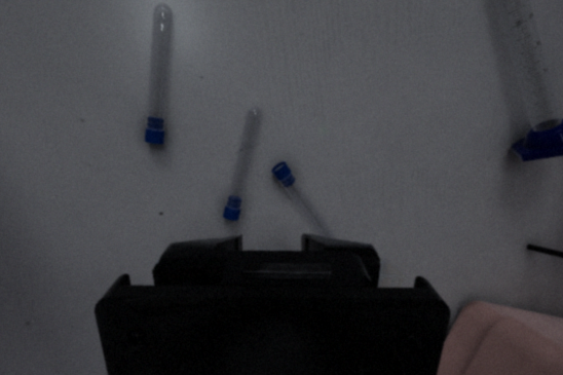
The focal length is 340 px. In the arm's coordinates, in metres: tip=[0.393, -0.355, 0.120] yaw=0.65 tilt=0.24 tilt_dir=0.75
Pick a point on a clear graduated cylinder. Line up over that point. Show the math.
Clear graduated cylinder: at (530, 53)
Spot straight below the gripper: (249, 207)
Gap right in the image ≈ 0.213 m
Gap up in the image ≈ 0.113 m
Image right, in the arm's axes = (cos(yaw), sin(yaw)) = (cos(0.65), sin(0.65)) = (0.796, 0.605)
Image up, in the arm's axes = (-sin(yaw), cos(yaw)) = (-0.605, 0.796)
Move = gap right × image right + gap up × image up = 0.213 × (0.796, 0.605) + 0.113 × (-0.605, 0.796) = (0.101, 0.219) m
Target = tip + move = (0.393, -0.355) + (0.101, 0.219) = (0.494, -0.136) m
Length of the move = √(0.101² + 0.219²) = 0.241 m
Already lined up (within 0.02 m)? 0.241 ≥ 0.02, so no
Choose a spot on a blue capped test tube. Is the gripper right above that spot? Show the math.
Blue capped test tube: at (156, 71)
Spot straight below the gripper: (249, 207)
Gap right in the image ≈ -0.060 m
Gap up in the image ≈ 0.098 m
Image right, in the arm's axes = (cos(yaw), sin(yaw)) = (cos(0.65), sin(0.65)) = (0.796, 0.605)
Image up, in the arm's axes = (-sin(yaw), cos(yaw)) = (-0.605, 0.796)
Move = gap right × image right + gap up × image up = -0.060 × (0.796, 0.605) + 0.098 × (-0.605, 0.796) = (-0.107, 0.042) m
Target = tip + move = (0.393, -0.355) + (-0.107, 0.042) = (0.286, -0.313) m
Length of the move = √((-0.107)² + 0.042²) = 0.115 m
Lined up (within 0.02 m)? 0.115 ≥ 0.02, so no
